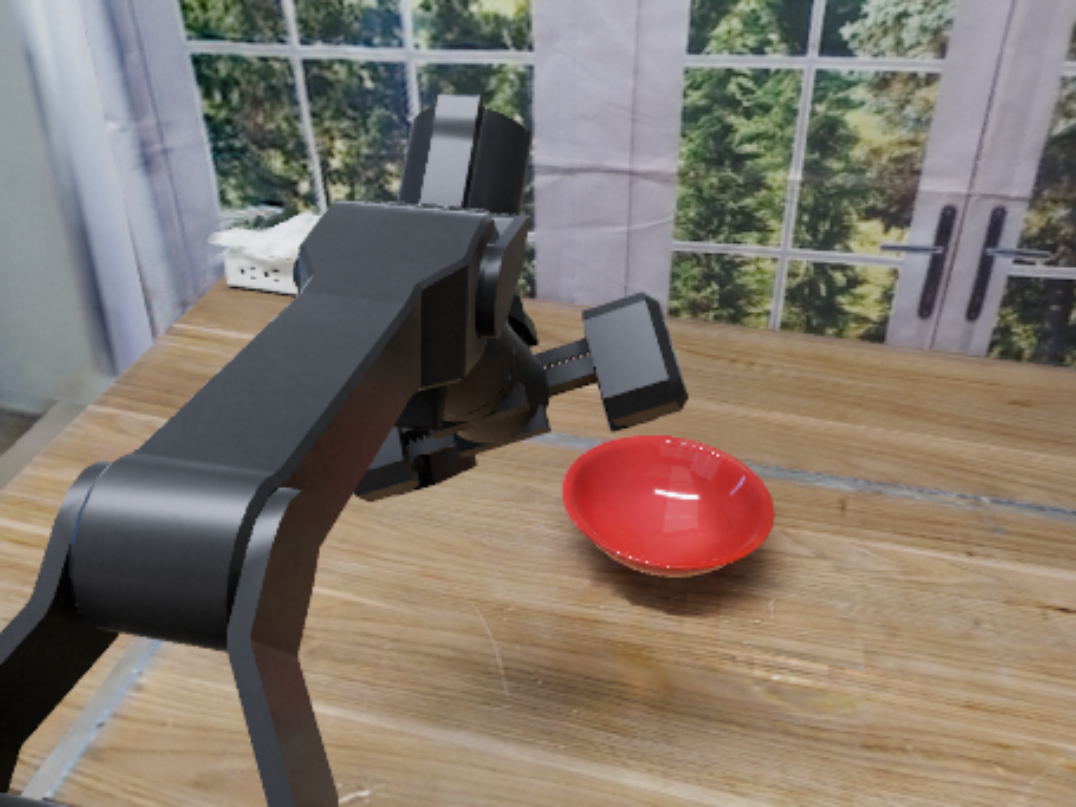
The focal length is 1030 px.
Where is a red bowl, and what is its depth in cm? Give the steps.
Position in the image: (677, 524)
Endpoints: (565, 506), (772, 506)
Span in pixels = 772 - 565 = 207 px
Real span ≈ 16.1 cm
Distance from the camera = focal length * real span / span in pixels = 1030 * 16.1 / 207 = 80.1 cm
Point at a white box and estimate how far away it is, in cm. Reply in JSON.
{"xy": [273, 275], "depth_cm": 120.4}
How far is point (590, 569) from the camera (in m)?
0.827
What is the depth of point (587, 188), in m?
1.117
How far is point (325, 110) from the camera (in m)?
1.149
